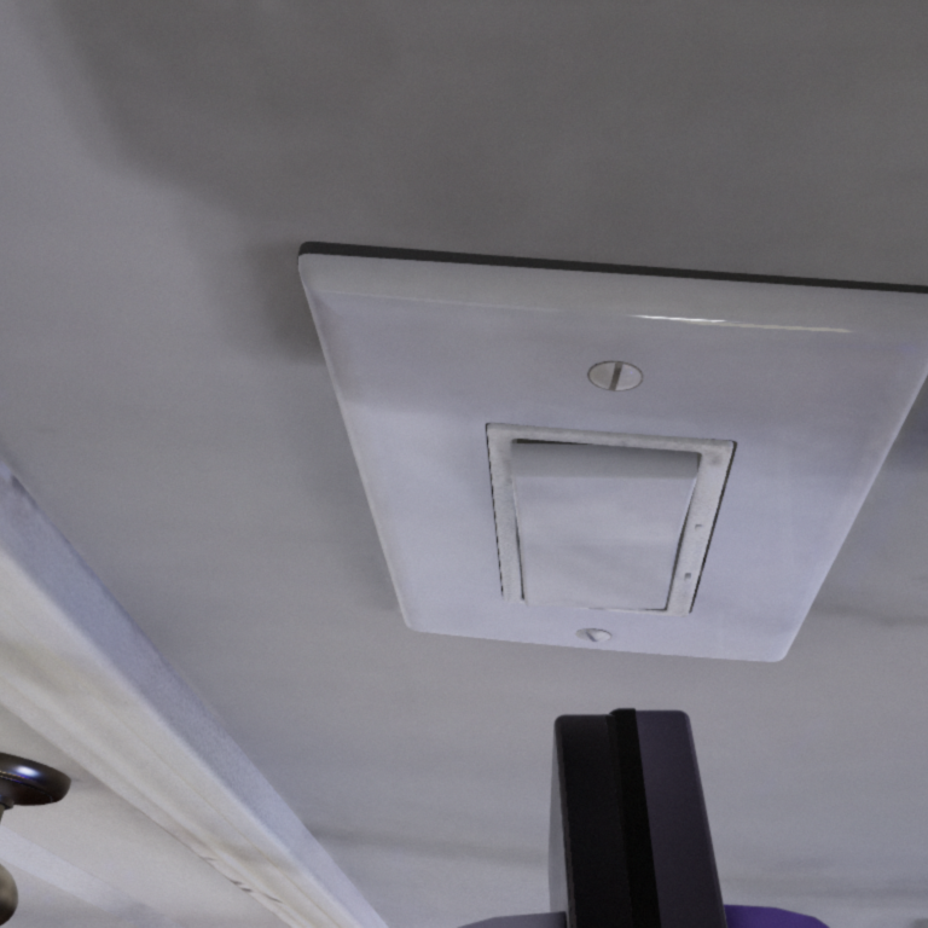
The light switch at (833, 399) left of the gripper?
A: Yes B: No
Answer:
B
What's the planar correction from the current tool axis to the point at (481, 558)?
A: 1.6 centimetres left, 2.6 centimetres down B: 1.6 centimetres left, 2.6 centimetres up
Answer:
A
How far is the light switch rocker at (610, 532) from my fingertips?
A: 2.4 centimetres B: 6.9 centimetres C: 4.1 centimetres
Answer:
B
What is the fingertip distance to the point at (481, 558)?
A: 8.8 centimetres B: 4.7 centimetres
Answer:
A
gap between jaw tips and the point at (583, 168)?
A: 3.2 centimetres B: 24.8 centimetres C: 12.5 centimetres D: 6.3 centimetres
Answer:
D
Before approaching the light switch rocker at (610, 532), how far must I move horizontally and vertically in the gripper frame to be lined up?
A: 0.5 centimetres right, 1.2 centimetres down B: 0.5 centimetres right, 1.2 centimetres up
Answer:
A
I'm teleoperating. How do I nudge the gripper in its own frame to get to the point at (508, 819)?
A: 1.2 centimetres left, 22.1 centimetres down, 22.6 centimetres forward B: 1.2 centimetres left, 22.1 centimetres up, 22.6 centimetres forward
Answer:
A
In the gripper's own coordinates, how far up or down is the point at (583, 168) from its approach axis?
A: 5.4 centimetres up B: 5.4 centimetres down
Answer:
A
